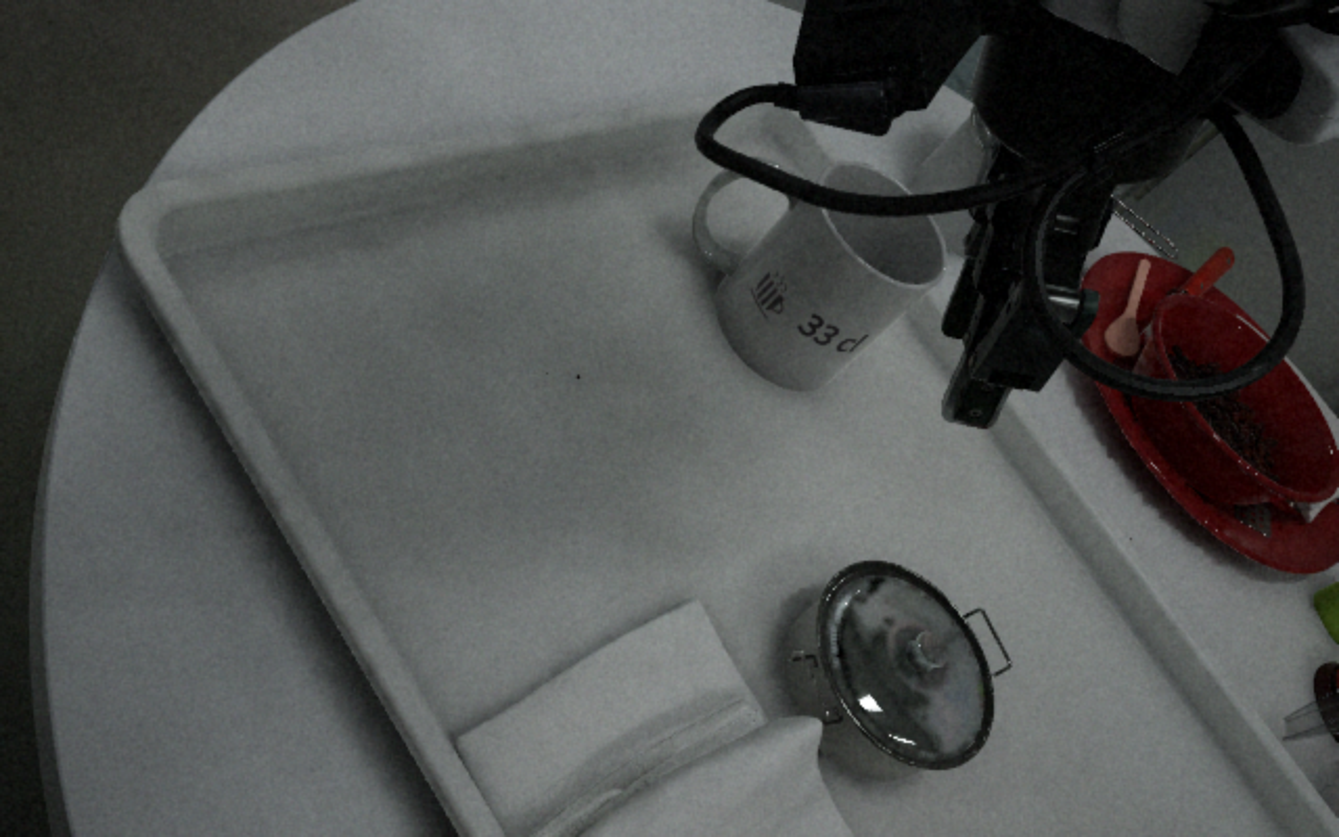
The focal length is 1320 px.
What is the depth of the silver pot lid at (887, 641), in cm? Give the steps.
Real size ~ 9.3 cm
Edge pixels: (845, 577), (964, 757)
Size in pixels = sqrt((964 - 845)**2 + (757 - 577)**2) = 216 px
Distance from the camera = focal length * real size / size in pixels = 1320 * 9.3 / 216 = 56.8 cm
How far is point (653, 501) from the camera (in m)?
0.614
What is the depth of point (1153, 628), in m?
0.745
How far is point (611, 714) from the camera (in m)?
0.536
